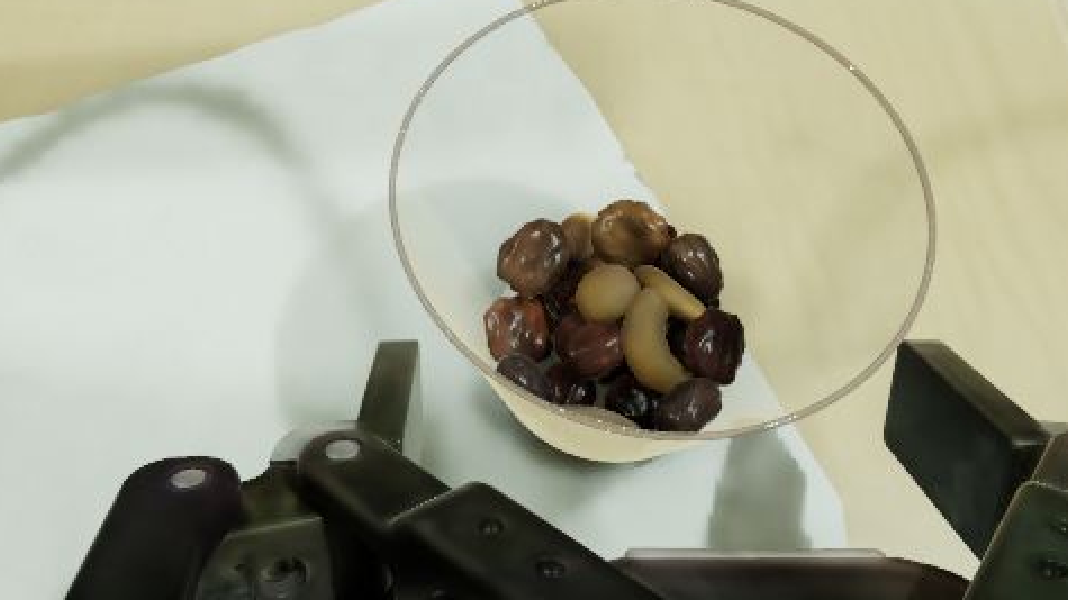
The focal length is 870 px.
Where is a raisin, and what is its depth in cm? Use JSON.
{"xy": [691, 259], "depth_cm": 19.2}
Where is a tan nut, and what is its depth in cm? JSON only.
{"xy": [599, 297], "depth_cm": 18.5}
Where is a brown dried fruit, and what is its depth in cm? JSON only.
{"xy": [540, 243], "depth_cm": 19.1}
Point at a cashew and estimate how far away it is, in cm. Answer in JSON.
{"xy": [648, 308], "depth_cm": 18.4}
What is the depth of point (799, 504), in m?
0.18
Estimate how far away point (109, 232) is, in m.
0.22
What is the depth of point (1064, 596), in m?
0.08
